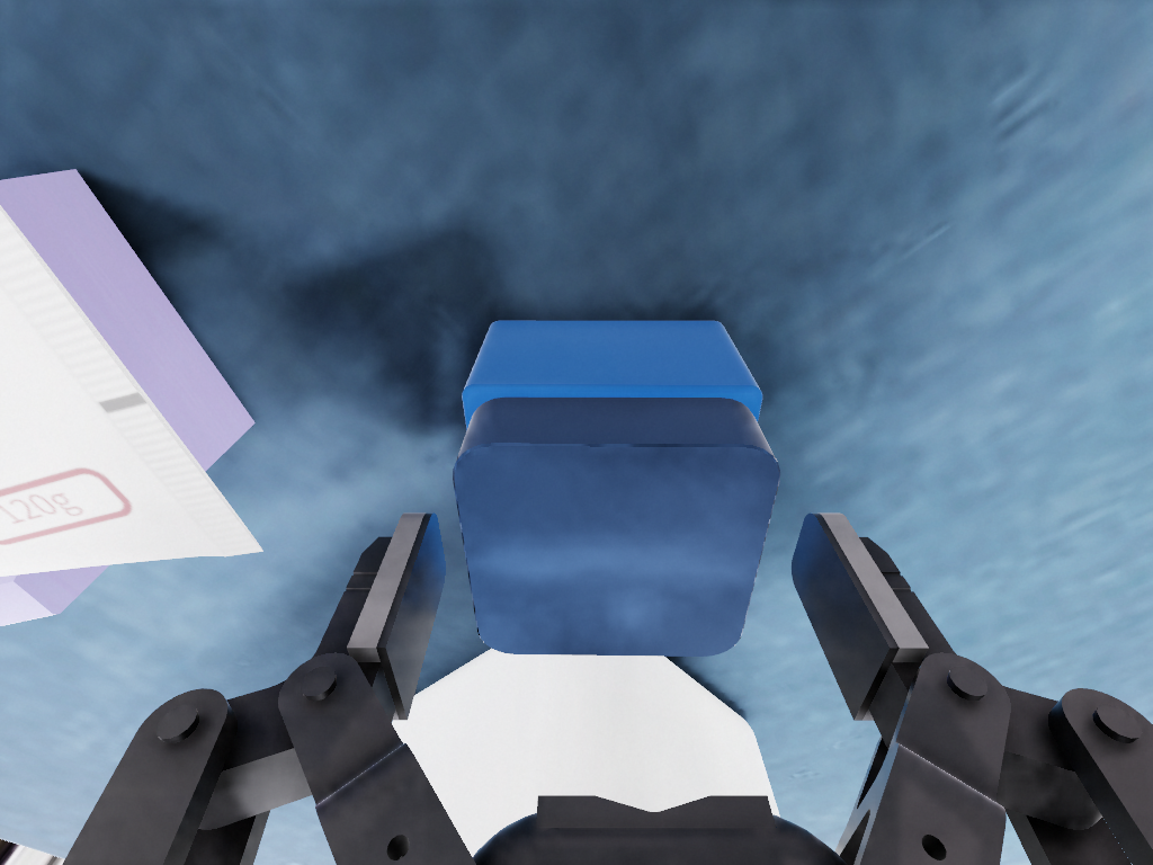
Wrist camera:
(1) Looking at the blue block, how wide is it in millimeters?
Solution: 61 mm
